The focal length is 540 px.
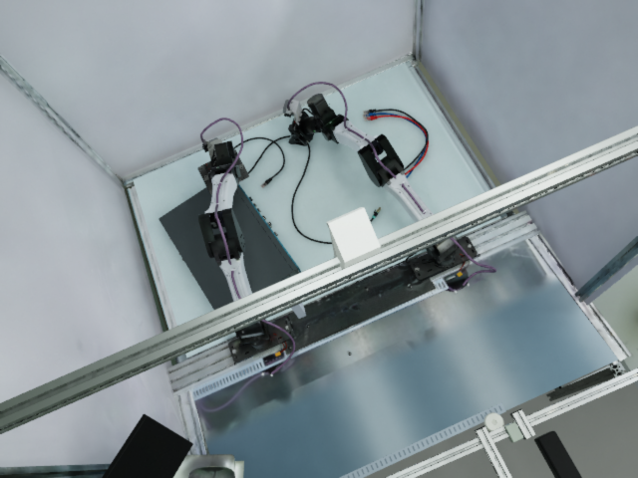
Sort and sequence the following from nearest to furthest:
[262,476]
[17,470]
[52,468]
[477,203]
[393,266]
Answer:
[477,203], [17,470], [52,468], [262,476], [393,266]

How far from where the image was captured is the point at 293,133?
6.008 feet

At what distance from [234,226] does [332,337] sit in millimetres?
481

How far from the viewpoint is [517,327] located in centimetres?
157.8

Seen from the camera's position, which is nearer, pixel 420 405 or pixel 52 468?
pixel 52 468

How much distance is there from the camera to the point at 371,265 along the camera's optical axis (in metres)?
0.690

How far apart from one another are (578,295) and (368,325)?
2.028ft

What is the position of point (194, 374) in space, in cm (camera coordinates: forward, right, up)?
(165.7, -38.1, -41.8)

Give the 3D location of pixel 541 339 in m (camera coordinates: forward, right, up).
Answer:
(1.556, 0.643, -0.289)

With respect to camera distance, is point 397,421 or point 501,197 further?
point 397,421

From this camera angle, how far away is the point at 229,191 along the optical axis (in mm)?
1508

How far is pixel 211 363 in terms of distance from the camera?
1.672m

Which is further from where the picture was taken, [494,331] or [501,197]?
[494,331]

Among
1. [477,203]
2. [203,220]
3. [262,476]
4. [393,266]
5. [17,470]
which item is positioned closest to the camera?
[477,203]

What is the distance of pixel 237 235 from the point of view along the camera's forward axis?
1413mm

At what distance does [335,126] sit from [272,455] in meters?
1.026

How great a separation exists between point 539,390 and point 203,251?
109.6 cm

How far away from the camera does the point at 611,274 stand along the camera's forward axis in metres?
1.341

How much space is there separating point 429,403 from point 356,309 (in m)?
0.346

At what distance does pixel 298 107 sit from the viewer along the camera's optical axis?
70.24 inches

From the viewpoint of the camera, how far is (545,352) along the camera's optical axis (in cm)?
154.1

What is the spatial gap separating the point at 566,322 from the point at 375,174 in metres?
0.701

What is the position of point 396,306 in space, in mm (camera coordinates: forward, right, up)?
(1651, 236, -206)
